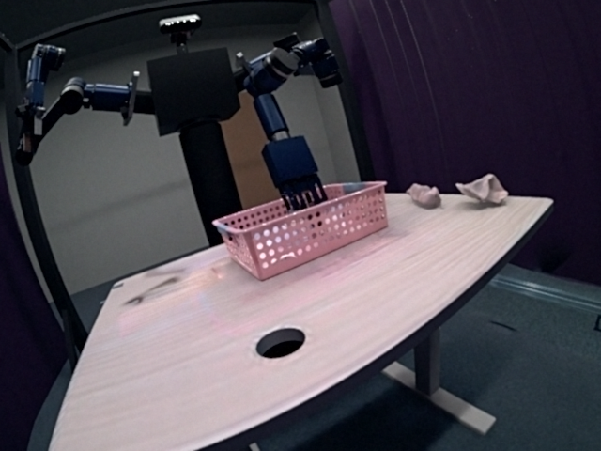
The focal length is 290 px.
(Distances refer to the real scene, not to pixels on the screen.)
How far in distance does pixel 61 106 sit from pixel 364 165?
5.768 ft

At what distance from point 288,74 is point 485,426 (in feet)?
3.243

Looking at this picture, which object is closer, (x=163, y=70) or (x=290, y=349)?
(x=163, y=70)

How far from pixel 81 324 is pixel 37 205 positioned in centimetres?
70.1

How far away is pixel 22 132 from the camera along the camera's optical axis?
1.648 feet

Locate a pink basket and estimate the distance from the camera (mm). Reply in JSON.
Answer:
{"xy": [327, 243], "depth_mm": 475}

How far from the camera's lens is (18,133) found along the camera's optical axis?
3.172ft

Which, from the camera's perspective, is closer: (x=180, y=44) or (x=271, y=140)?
(x=271, y=140)

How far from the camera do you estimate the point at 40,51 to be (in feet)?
1.653

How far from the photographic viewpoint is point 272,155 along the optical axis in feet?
1.704

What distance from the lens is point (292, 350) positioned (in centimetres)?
117.9

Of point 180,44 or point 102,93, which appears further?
point 180,44

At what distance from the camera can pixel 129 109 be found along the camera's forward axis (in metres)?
0.765

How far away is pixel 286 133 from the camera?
541mm

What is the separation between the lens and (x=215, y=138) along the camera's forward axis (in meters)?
0.926

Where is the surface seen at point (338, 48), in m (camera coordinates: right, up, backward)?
(0.265, 1.232, -1.768)

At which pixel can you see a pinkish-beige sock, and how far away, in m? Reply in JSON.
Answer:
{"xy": [486, 194], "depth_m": 0.472}

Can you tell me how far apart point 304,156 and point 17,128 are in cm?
160.0

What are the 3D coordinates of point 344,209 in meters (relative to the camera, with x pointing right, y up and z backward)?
(0.073, 0.026, -0.483)
